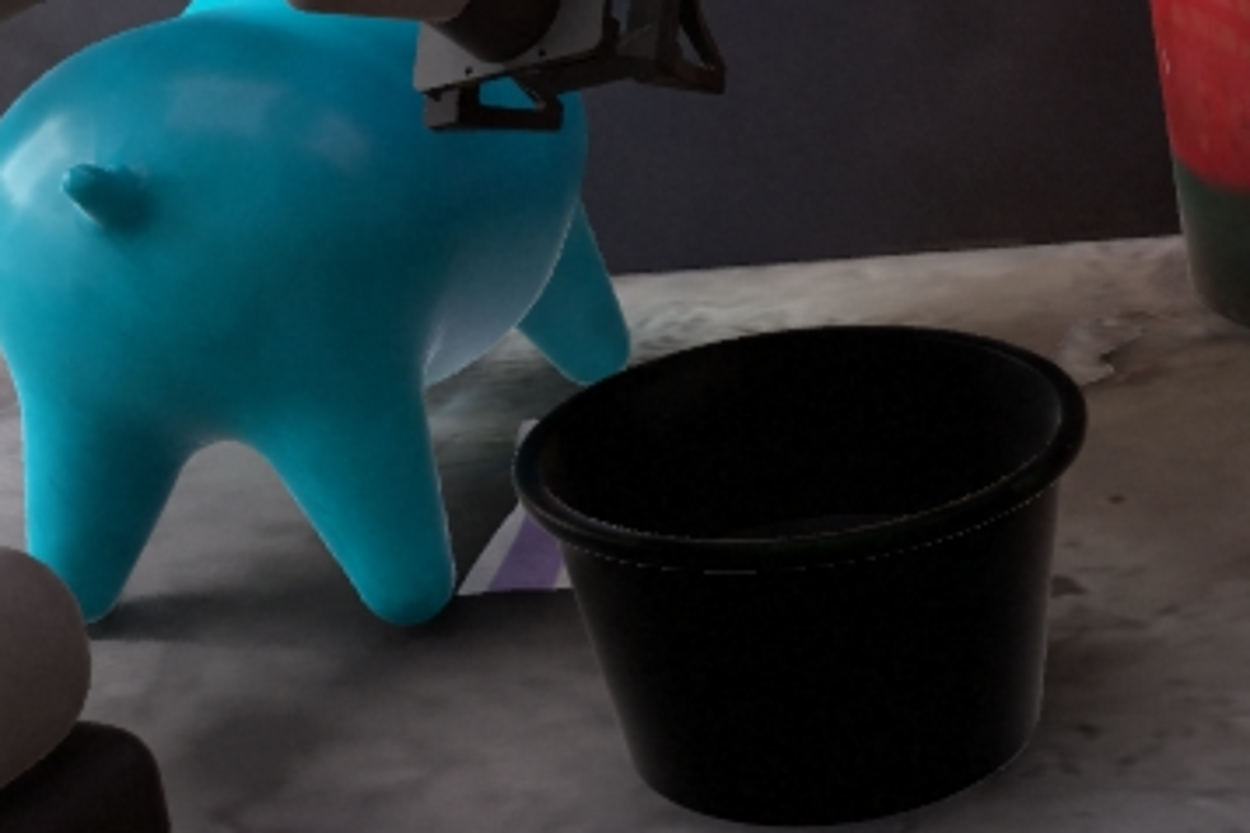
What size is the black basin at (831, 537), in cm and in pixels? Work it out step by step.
Physical span ~ 20.6 cm
Edge pixels: (567, 577), (1053, 577)
Span in pixels = 1053 - 567 = 486 px
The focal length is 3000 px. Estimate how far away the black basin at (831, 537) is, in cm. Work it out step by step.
Distance from the camera = focal length * physical span / span in pixels = 3000 * 20.6 / 486 = 127.2 cm
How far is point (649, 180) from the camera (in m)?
1.955
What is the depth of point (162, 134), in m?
1.411
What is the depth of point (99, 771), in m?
1.153
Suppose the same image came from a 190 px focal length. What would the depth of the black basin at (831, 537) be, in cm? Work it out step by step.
Distance from the camera = focal length * physical span / span in pixels = 190 * 20.6 / 486 = 8.1 cm
